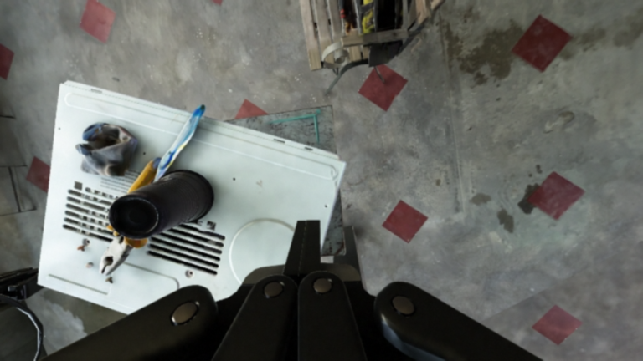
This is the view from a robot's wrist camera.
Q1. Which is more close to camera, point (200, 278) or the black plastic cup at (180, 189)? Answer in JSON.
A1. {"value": "black plastic cup at (180, 189)"}

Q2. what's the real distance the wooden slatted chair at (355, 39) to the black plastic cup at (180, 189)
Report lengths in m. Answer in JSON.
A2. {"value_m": 0.756}

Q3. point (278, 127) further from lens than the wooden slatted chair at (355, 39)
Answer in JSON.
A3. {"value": false}

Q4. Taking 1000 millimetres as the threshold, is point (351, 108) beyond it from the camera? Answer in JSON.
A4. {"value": true}

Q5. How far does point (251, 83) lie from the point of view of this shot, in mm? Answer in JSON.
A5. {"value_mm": 1354}

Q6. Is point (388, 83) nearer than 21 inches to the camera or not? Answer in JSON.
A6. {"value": false}

